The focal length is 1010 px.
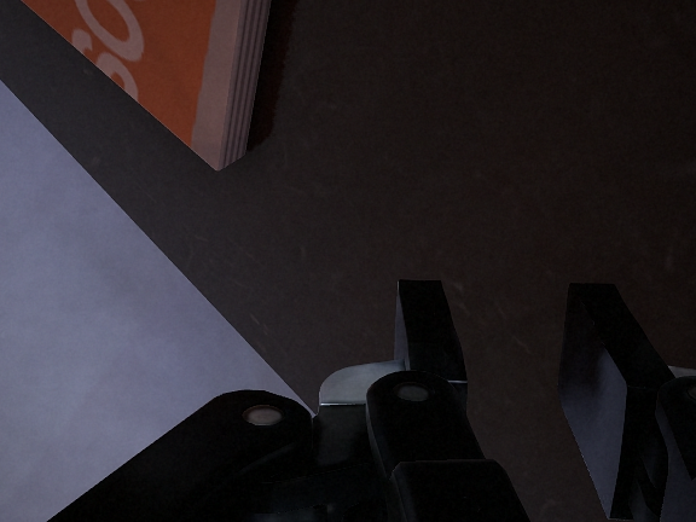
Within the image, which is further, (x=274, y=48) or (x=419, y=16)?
(x=274, y=48)

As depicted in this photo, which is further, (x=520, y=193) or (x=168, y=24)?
(x=168, y=24)

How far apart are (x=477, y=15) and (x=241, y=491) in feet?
0.43

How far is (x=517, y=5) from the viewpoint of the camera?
0.20 metres

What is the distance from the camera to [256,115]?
28.2cm

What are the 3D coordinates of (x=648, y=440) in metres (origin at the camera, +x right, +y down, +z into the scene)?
(0.039, 0.023, 0.131)

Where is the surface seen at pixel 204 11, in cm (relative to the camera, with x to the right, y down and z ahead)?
(-3.6, -6.2, 25.1)

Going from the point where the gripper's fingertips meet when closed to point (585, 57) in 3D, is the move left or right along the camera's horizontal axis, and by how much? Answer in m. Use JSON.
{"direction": "right", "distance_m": 0.020}

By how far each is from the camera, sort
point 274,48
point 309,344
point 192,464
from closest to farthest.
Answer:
point 192,464
point 274,48
point 309,344

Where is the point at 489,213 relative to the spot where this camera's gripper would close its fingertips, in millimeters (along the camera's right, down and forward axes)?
(8, -24, 68)

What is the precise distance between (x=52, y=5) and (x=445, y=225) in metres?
0.14

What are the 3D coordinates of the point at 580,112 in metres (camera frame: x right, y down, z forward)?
(0.047, -0.030, 0.205)

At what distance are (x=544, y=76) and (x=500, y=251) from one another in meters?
0.05

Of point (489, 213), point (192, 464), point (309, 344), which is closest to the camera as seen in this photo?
point (192, 464)

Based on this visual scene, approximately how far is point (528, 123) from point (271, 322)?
0.503 ft

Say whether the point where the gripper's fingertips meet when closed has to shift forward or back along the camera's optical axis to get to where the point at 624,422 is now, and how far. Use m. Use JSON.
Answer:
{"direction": "back", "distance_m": 0.036}

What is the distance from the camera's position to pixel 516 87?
21.2 centimetres

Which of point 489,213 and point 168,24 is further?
point 168,24

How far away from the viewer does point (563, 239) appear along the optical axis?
22.8cm

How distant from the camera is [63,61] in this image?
341mm

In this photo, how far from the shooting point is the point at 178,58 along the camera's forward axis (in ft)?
0.89

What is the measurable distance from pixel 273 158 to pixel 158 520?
0.20 m

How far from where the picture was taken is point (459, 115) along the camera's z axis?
228 mm

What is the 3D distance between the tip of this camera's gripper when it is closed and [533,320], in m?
0.08

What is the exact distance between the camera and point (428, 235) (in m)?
0.26

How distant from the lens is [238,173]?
30.6 centimetres

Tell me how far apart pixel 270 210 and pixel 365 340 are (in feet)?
0.16
